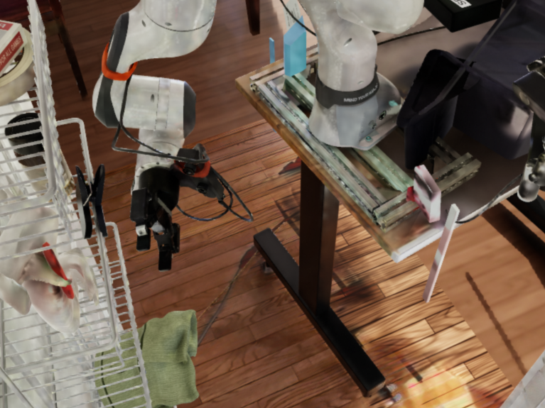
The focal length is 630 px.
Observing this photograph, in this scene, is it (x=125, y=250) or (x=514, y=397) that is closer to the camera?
(x=514, y=397)

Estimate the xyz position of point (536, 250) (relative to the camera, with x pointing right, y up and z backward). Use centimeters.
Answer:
(88.5, -15.7, -215.7)

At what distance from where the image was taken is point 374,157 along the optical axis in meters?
1.32

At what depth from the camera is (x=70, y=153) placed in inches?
97.54

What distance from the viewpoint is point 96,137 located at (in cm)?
253.0

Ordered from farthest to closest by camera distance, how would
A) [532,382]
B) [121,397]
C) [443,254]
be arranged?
1. [443,254]
2. [532,382]
3. [121,397]

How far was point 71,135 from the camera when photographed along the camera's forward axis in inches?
100.04

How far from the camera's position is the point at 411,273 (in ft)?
6.92

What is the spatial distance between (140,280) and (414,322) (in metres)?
0.91

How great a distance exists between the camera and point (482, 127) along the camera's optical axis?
1.35 metres

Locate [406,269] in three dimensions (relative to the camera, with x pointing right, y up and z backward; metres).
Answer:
(0.443, -0.219, -2.119)

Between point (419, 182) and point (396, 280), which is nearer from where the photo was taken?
point (419, 182)

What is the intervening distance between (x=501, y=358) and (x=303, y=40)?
1152mm

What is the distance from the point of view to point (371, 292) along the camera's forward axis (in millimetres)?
2068

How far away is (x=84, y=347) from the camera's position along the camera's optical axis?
109.7 centimetres

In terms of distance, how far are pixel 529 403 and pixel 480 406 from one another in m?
0.76

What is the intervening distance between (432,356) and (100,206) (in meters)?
1.54
